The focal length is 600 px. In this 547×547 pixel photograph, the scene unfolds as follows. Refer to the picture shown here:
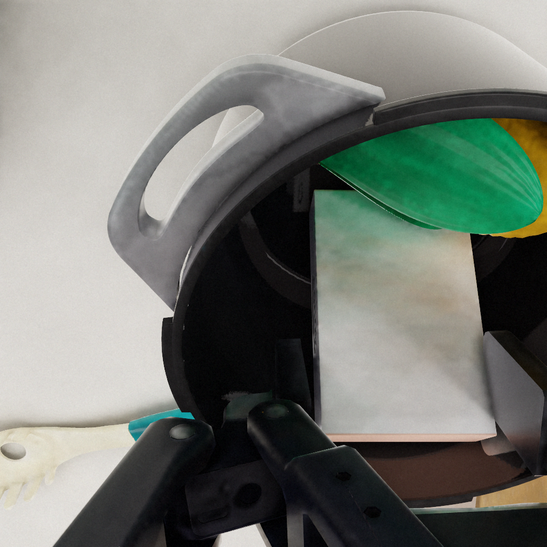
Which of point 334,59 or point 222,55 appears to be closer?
point 334,59

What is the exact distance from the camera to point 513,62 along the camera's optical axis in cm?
11.9

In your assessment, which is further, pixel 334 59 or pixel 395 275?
pixel 395 275

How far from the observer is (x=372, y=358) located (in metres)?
0.163

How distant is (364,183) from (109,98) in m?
0.089

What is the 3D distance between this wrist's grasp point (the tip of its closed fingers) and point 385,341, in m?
0.008

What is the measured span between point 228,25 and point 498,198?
0.091 m

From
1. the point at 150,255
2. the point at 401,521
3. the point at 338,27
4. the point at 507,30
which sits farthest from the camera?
the point at 507,30

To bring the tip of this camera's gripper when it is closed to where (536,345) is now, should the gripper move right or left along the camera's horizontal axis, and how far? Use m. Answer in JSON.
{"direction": "right", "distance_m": 0.045}

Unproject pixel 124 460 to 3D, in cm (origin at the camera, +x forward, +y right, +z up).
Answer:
(10.6, -2.6, -3.3)

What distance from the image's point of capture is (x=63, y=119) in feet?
0.634

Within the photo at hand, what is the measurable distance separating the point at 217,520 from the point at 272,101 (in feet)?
0.258

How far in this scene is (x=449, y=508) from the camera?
0.313 feet

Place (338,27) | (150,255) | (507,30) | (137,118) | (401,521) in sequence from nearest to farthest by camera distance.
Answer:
1. (401,521)
2. (150,255)
3. (338,27)
4. (507,30)
5. (137,118)

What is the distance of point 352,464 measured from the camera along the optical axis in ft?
0.311

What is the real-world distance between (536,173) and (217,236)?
0.078 metres

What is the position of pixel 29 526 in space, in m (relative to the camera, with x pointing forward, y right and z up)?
(0.337, -0.138, -0.143)

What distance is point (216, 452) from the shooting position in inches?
4.59

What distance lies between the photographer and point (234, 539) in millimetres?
331

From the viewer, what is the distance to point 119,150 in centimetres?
19.8

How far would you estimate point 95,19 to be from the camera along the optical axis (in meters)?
0.175

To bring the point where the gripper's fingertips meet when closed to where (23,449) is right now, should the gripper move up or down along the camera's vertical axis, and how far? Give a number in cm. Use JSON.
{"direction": "down", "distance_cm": 6.2}

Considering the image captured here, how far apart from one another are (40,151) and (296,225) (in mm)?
89

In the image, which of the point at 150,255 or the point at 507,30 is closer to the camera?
the point at 150,255

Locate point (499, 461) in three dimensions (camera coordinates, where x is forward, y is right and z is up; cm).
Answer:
(16.3, 6.2, -5.1)

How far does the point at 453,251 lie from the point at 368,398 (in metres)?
0.051

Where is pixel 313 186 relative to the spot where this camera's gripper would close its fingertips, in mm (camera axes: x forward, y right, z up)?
(22, -20, 53)
